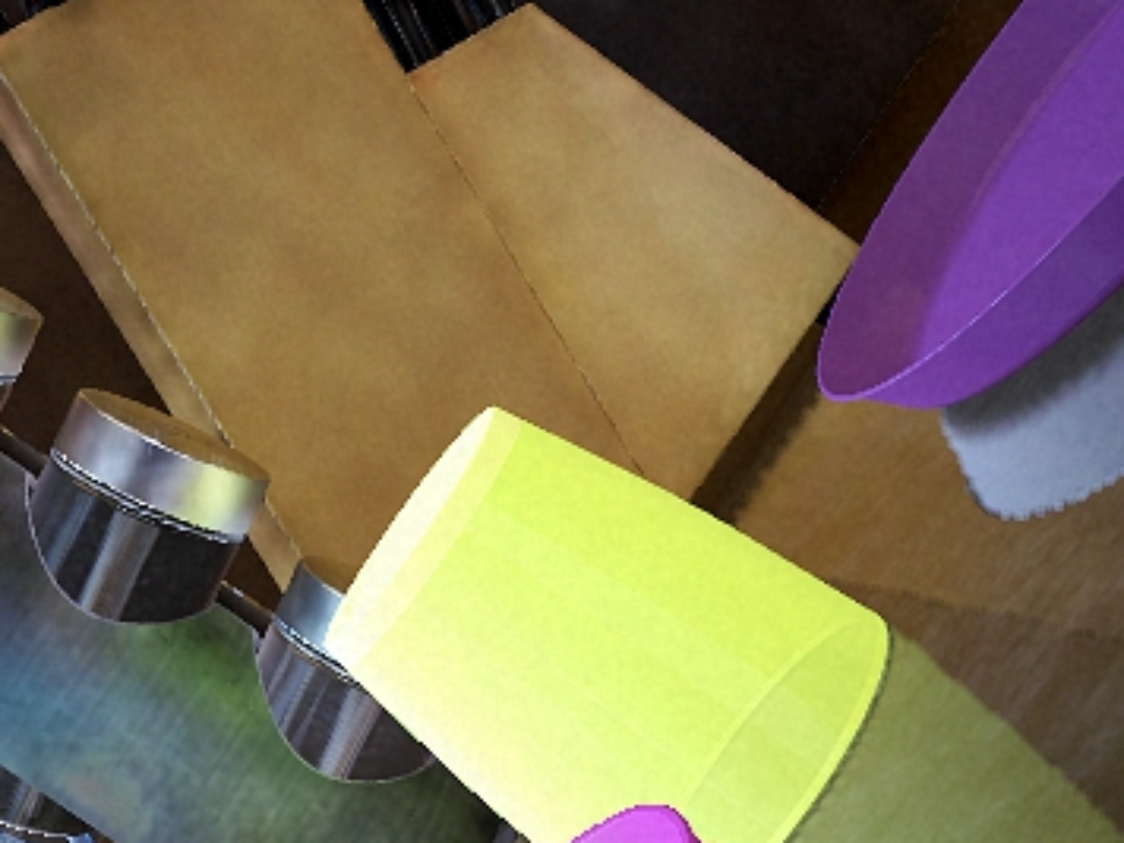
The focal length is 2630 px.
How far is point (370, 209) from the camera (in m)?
0.669
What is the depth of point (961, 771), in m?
0.410
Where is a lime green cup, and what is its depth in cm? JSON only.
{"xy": [746, 702], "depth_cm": 46.4}
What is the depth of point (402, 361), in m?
0.672
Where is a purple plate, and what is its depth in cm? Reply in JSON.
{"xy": [999, 178], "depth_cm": 61.6}
